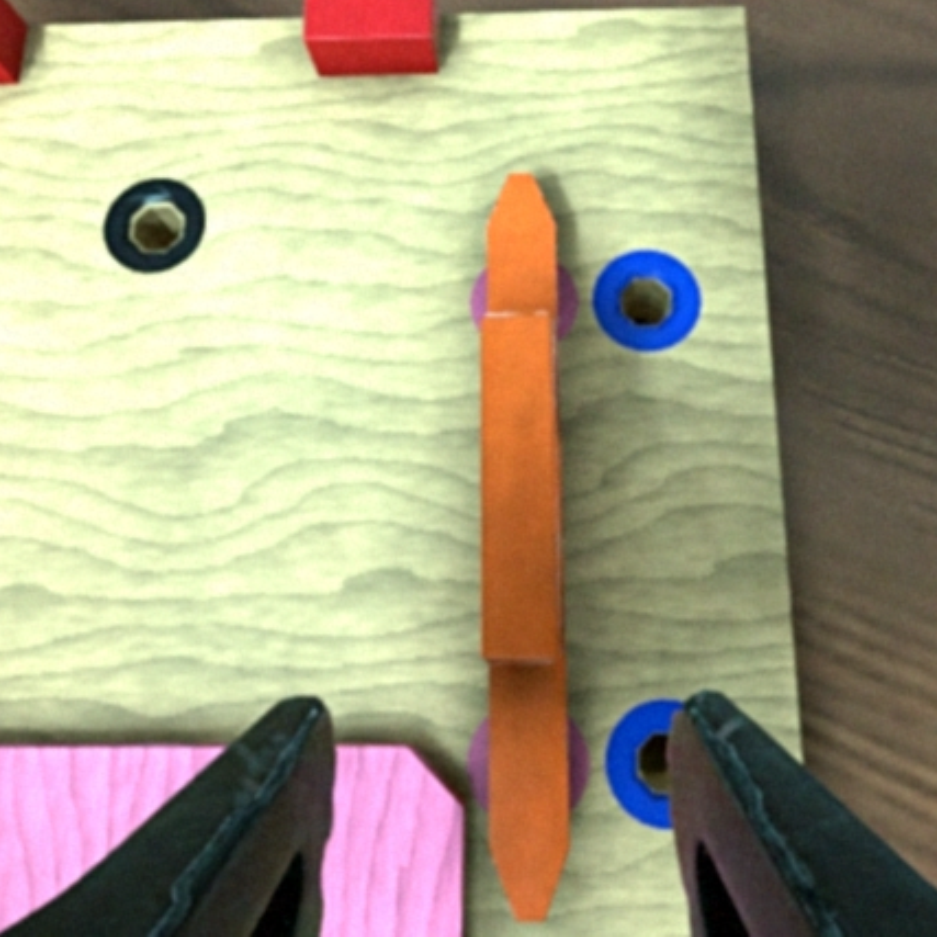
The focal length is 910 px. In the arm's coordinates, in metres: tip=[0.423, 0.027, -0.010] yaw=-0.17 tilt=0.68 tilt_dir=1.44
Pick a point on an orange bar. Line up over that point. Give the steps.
Orange bar: at (536, 782)
Spot straight below the gripper: (522, 706)
Offset right in the picture ≈ 0.002 m
Offset up in the picture ≈ -0.011 m
Picture right, in the arm's axes = (cos(yaw), sin(yaw)) = (cos(-0.17), sin(-0.17)) = (0.986, -0.169)
Picture up, in the arm's axes = (-sin(yaw), cos(yaw)) = (0.169, 0.986)
Move = offset right × picture right + offset up × picture up = 0.002 × (0.986, -0.169) + (-0.011) × (0.169, 0.986) = (0.000, -0.011) m
Target = tip + move = (0.423, 0.027) + (0.000, -0.011) = (0.423, 0.016) m
Distance to move = √(0.000² + (-0.011)²) = 0.011 m
Lined up to begin with (within 0.02 m)? 0.011 < 0.02, so yes
